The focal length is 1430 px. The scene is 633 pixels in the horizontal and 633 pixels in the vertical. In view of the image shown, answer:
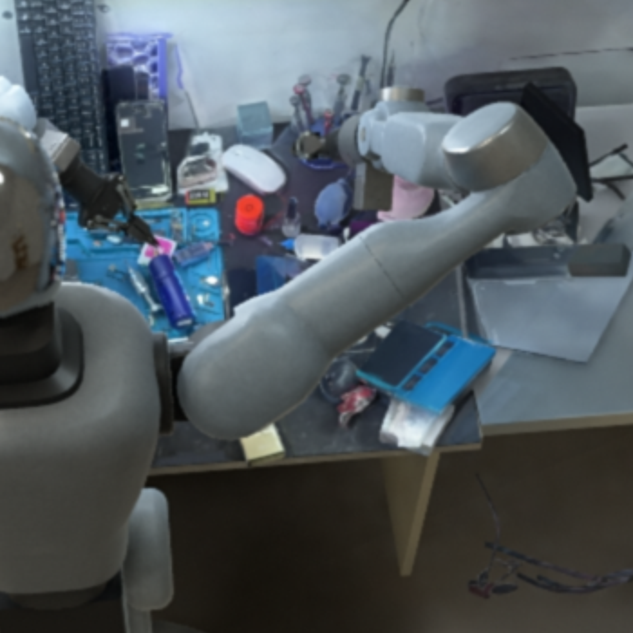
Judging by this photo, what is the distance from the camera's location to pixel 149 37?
209.4 centimetres

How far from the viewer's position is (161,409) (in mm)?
1394

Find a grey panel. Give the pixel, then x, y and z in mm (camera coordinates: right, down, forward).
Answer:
(563,304), at (359, -18, 2118)

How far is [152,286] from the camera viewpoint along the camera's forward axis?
6.864ft

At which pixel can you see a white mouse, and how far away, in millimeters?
(252, 161), 2208 millimeters

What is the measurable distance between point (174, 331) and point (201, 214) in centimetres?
21.8

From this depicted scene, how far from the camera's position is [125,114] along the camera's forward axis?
2128mm

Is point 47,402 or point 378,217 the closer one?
point 47,402

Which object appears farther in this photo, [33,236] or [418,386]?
[418,386]

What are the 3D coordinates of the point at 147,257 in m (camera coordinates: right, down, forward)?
(-0.250, -0.087, 2.110)

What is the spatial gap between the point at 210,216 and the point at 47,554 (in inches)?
30.81

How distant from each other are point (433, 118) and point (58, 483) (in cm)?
58.2

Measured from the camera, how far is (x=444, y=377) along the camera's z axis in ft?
6.49

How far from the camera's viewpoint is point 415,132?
1571 mm

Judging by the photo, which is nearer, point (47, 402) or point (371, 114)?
point (47, 402)

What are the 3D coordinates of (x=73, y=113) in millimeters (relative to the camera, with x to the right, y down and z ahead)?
(-360, -301, 2092)

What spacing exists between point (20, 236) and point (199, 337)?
0.33 meters

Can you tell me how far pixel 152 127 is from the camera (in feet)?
7.02

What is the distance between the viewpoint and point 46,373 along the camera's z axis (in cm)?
131.3
